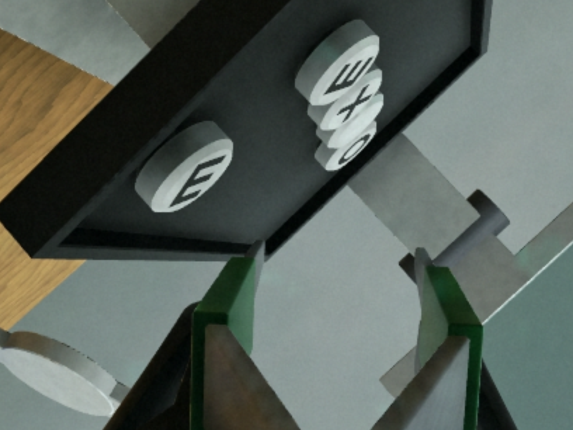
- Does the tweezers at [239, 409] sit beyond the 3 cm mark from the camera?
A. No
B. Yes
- B. Yes
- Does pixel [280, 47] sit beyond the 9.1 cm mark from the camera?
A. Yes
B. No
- A. Yes
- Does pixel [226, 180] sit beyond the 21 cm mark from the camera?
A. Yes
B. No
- B. No
